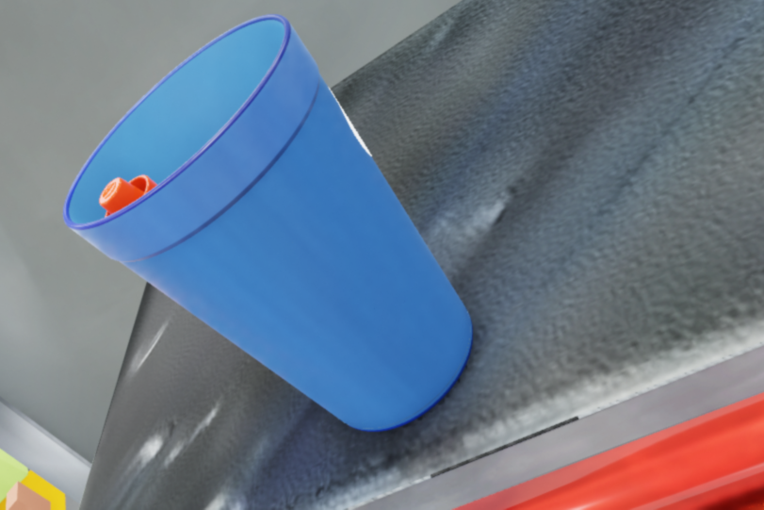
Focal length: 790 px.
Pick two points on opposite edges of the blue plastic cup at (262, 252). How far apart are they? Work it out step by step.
True size ≈ 13.6 cm
Opposite edges: (154, 86), (379, 431)
Size in the image = sqrt((379 - 154)^2 + (431 - 86)^2) = 412 px
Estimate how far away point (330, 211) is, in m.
0.211
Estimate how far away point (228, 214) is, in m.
0.198
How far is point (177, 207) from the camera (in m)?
0.193
